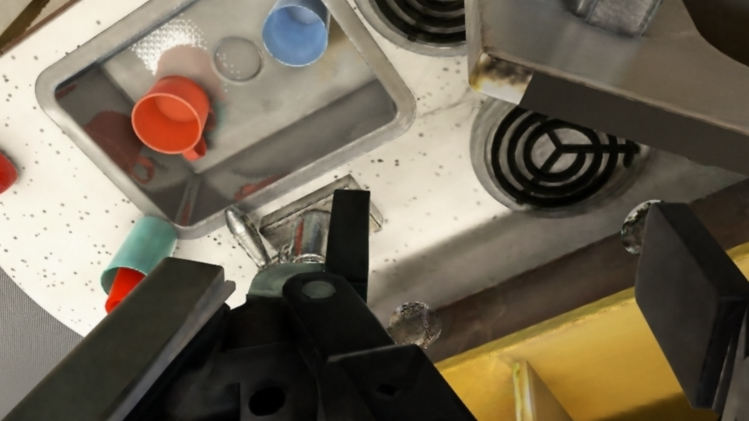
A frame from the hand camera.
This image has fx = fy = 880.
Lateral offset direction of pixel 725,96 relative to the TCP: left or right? right
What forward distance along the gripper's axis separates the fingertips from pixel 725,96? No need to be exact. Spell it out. one inch
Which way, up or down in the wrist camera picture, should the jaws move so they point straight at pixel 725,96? up
